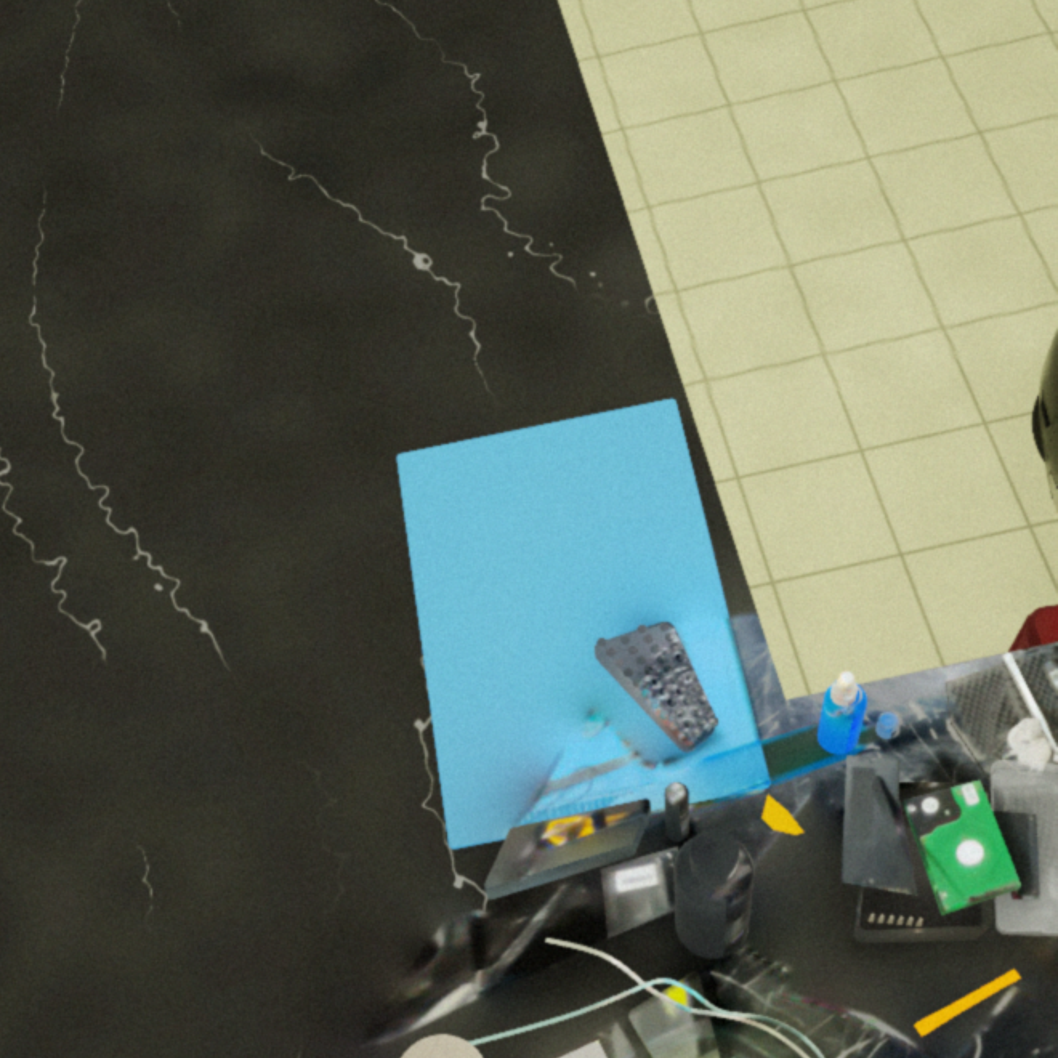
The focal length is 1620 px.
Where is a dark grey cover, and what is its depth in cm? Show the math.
Pixel: (869, 834)
Endpoints: (843, 825), (903, 825)
Size in pixels = 903 - 843 = 60 px
True size ≈ 5.1 cm
Depth = focal length × true size / size in pixels = 1620 × 5.1 / 60 = 137.7 cm
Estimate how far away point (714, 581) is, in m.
1.591
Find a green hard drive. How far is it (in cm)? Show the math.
Pixel: (970, 827)
Endpoints: (942, 788), (982, 902)
Size in pixels = √((982 - 942)² + (902 - 788)²) = 121 px
True size ≈ 10.3 cm
Depth = focal length × true size / size in pixels = 1620 × 10.3 / 121 = 137.9 cm
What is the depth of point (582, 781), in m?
1.504
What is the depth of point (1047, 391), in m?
2.352
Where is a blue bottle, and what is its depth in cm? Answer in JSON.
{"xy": [848, 699], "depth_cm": 140.2}
